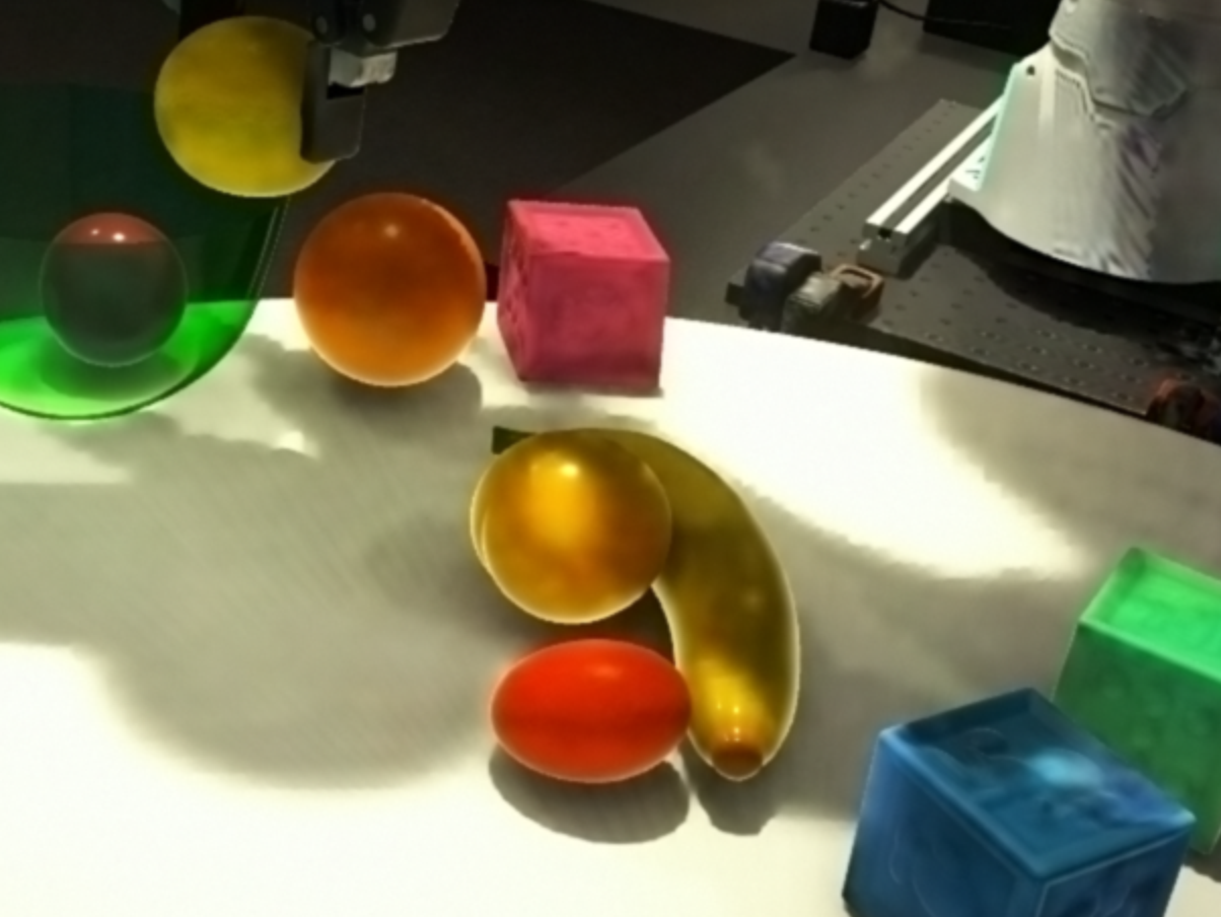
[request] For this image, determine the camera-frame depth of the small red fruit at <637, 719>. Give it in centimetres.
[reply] around 44.4 cm
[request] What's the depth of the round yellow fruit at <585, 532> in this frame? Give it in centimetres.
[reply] around 50.1 cm
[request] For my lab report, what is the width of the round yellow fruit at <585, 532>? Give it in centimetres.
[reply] around 5.9 cm
